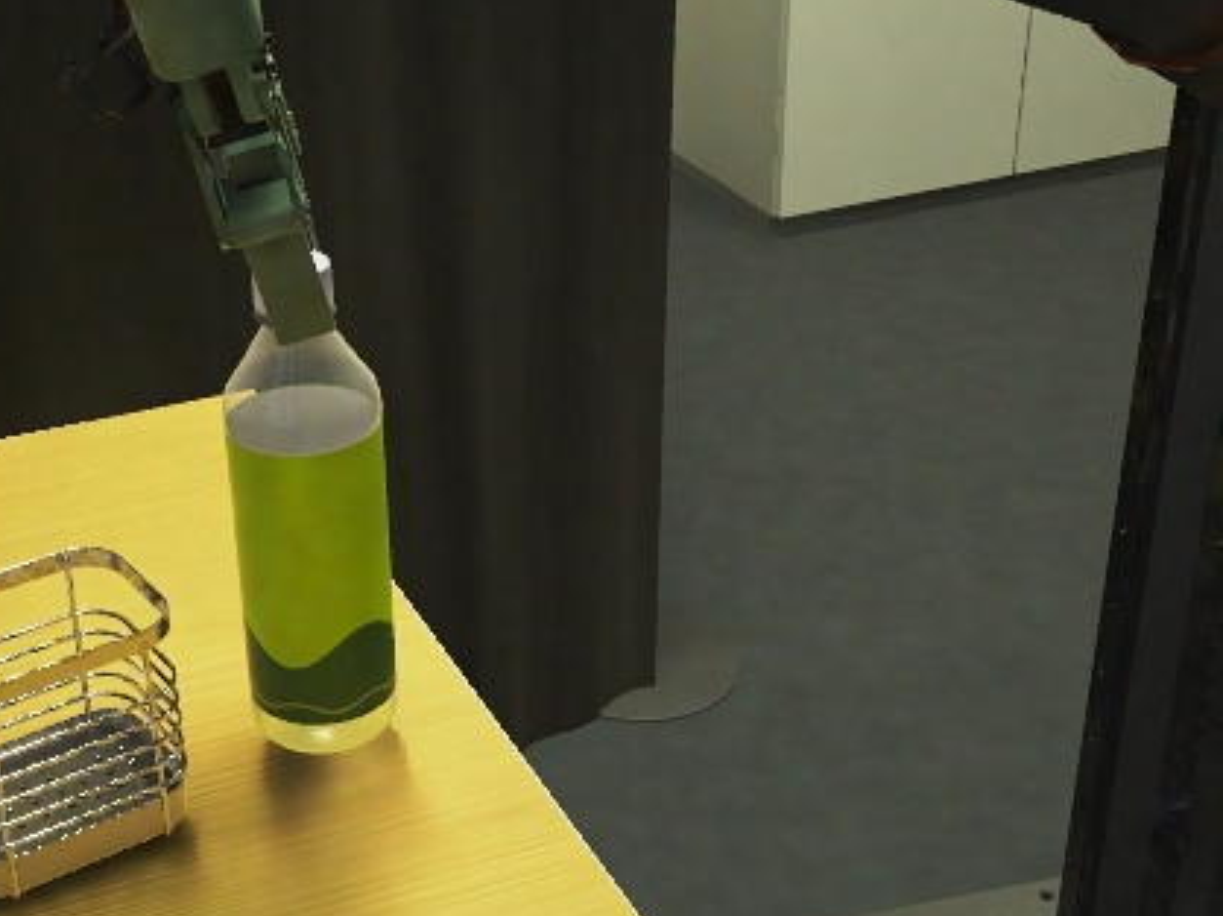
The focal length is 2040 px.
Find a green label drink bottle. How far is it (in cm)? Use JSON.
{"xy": [288, 528], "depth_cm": 80.3}
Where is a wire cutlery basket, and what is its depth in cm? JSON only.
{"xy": [138, 794], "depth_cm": 81.1}
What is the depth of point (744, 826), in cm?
200.4
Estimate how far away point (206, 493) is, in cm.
109.1
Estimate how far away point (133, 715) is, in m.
0.87
